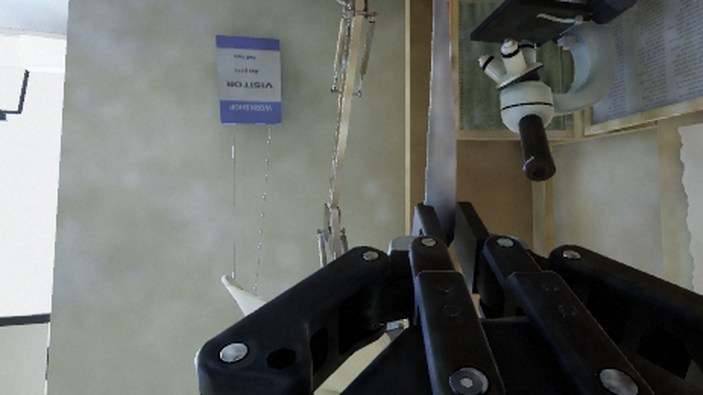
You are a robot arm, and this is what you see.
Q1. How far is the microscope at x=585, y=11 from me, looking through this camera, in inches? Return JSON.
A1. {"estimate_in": 15.1}

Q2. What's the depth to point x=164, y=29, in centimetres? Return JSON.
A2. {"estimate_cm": 60.2}

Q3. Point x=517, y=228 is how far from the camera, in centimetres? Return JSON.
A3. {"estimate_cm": 62.1}

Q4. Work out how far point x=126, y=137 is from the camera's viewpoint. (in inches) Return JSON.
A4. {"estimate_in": 23.2}

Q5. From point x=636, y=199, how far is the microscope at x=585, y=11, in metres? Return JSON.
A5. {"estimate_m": 0.259}

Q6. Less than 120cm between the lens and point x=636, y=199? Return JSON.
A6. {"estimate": true}

